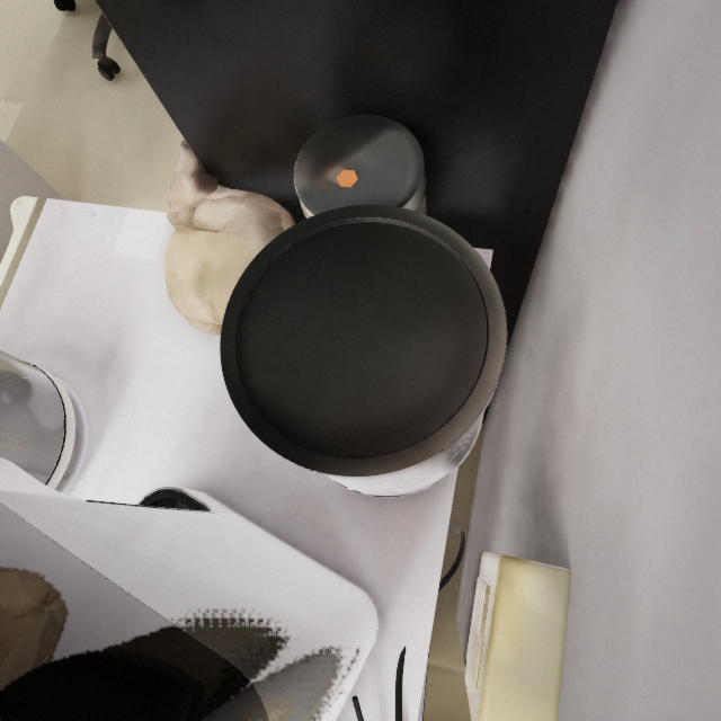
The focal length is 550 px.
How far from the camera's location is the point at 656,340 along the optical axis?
0.565 feet

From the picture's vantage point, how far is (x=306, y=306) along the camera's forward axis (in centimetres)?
32.3

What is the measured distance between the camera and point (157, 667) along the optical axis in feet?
0.47

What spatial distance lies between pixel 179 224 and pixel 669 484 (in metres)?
0.45

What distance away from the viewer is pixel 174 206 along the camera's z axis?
511 millimetres

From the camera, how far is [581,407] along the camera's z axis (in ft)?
0.87

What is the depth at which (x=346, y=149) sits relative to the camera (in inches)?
14.96

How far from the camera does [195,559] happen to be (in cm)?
26.1

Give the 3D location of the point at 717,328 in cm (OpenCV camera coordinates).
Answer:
(8.4, -0.8, 13.0)

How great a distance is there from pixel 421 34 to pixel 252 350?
21.0 cm

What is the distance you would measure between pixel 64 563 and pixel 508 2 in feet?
1.09

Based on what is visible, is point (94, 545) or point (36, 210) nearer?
point (94, 545)

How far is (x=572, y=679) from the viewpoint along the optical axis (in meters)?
0.20

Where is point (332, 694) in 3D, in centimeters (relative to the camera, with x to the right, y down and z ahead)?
(-1.2, 15.0, 24.8)

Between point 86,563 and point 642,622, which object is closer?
point 642,622

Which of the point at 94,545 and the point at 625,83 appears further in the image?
the point at 625,83

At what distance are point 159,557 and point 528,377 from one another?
0.37m

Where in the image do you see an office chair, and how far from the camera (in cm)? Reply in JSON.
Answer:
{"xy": [101, 39], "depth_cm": 169.8}
